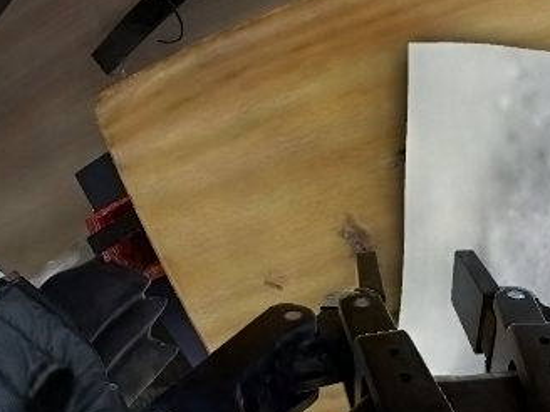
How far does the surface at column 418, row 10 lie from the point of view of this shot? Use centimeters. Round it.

roughly 16 centimeters

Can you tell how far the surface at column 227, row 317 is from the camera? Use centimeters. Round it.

roughly 21 centimeters

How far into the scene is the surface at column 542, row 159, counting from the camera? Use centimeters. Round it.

roughly 16 centimeters

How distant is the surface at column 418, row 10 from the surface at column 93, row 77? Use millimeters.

roughly 1168 millimeters

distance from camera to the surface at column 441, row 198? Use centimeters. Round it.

roughly 17 centimeters

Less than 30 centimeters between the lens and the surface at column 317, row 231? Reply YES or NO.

YES

